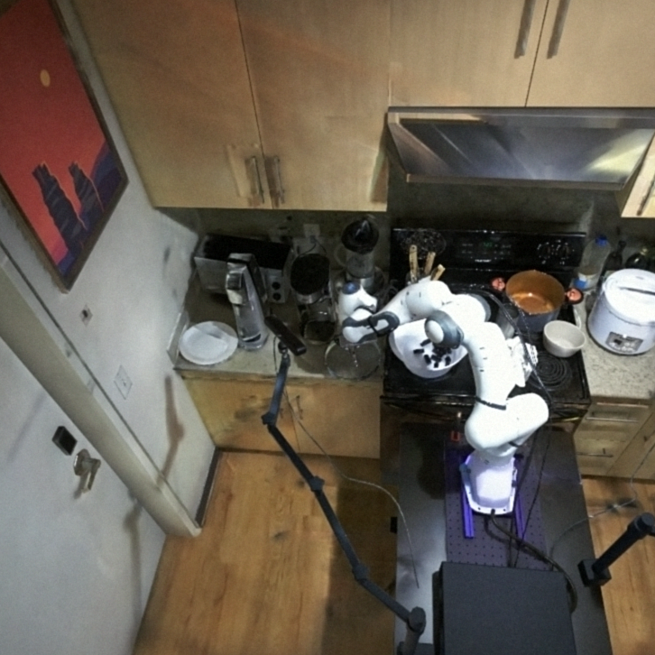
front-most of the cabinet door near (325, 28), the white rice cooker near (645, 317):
the cabinet door
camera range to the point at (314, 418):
2.59 metres
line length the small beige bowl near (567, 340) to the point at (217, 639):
1.94 metres
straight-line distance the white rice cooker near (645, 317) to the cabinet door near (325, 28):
1.47 metres
